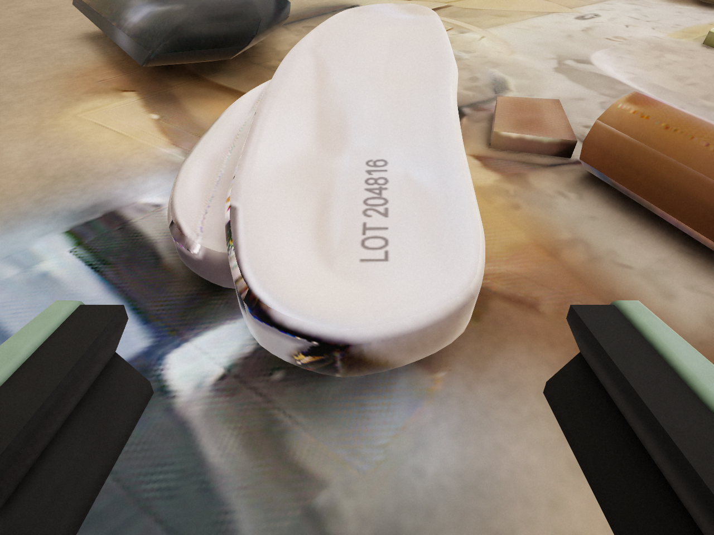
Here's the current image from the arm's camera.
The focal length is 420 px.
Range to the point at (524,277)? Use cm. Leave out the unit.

17.0

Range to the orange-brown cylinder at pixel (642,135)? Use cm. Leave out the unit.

18.3

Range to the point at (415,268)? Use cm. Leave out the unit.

11.2

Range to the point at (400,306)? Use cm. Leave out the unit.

9.9

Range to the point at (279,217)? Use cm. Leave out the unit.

13.2

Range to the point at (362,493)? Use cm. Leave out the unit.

11.3

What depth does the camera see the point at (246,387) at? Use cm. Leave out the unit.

13.6

